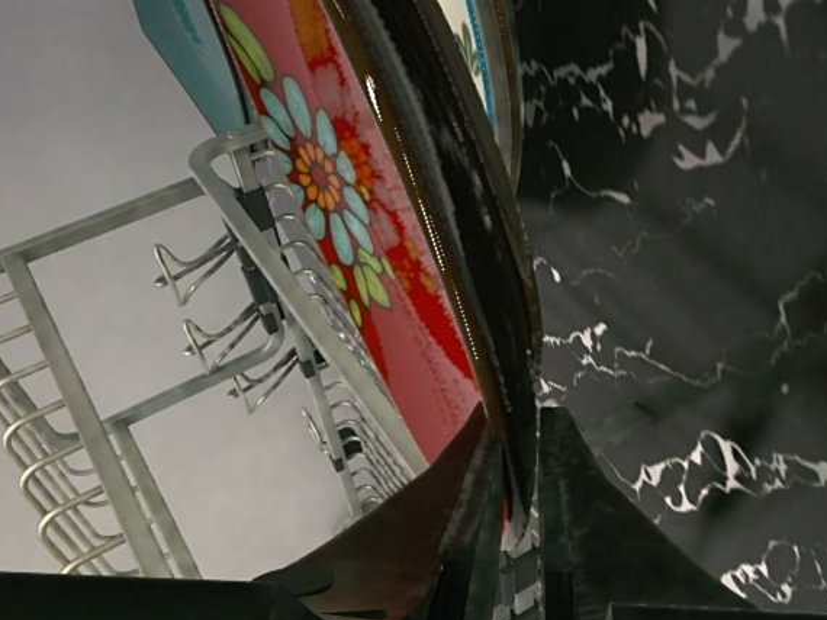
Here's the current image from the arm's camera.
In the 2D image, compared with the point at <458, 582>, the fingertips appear higher.
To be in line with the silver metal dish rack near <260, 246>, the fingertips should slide 0.14 metres left.
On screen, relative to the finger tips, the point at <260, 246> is higher.
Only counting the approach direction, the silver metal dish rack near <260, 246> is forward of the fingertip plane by 0.22 metres.
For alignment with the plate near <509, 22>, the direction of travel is left.
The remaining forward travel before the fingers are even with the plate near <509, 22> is 0.17 metres.
